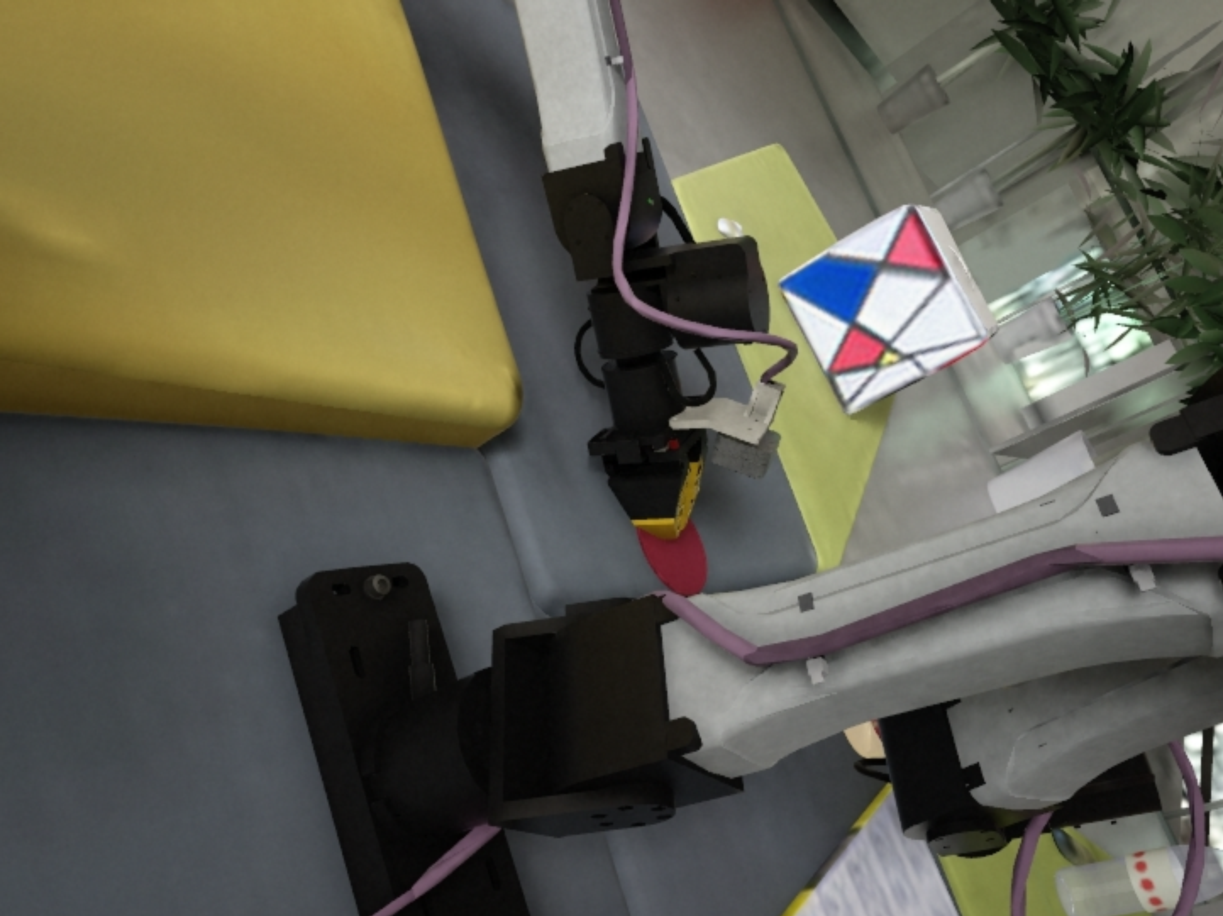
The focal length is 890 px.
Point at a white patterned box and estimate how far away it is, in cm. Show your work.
Location: (874, 322)
Edges: (809, 346), (965, 264)
Span in the image = √((965 - 809)² + (346 - 264)²) = 176 px
True span ≈ 24.2 cm
Distance = focal length · true span / span in the image = 890 · 24.2 / 176 = 122.4 cm
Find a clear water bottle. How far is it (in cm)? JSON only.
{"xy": [1081, 884], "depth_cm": 109.2}
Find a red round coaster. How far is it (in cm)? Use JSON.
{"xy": [680, 568], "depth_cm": 71.8}
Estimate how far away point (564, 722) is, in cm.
35.0
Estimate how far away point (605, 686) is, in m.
0.346
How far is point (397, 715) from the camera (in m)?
0.394
